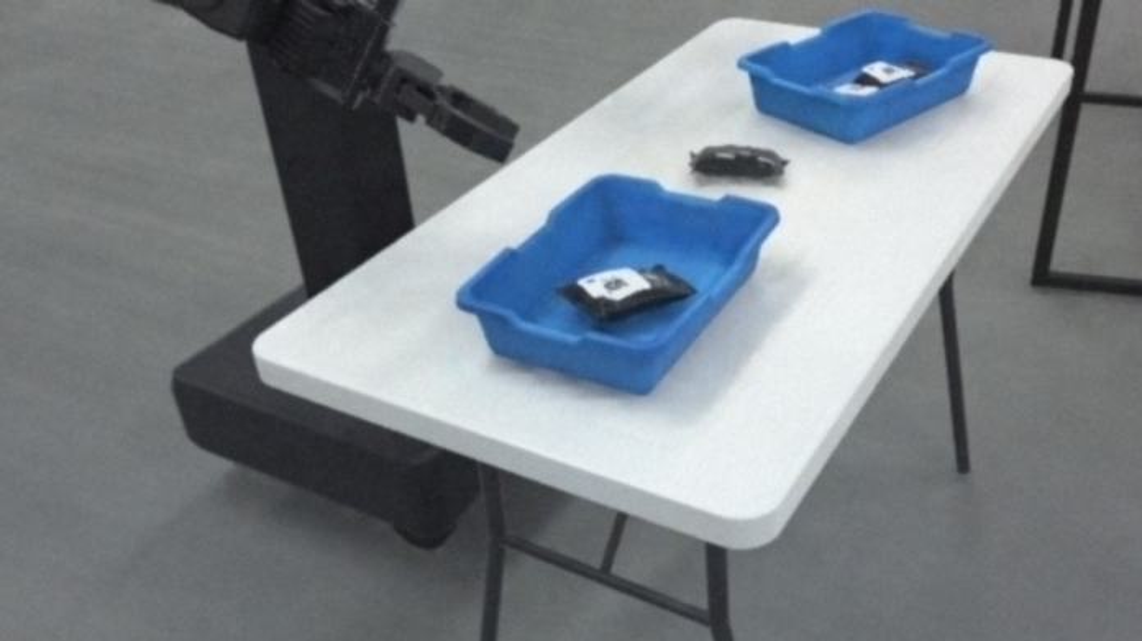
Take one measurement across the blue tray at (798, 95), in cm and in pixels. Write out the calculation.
True size ≈ 34.5 cm
Edge pixels: (761, 113), (977, 34)
Size in pixels = √((977 − 761)² + (113 − 34)²) = 230 px
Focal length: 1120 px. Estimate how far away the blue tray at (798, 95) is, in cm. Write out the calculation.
Depth = focal length × true size ÷ size in pixels = 1120 × 34.5 ÷ 230 = 168.0 cm
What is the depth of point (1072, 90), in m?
2.354
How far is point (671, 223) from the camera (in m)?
1.310
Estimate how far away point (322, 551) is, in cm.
204.2
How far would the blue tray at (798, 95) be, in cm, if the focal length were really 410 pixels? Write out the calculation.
Depth = focal length × true size ÷ size in pixels = 410 × 34.5 ÷ 230 = 61.5 cm
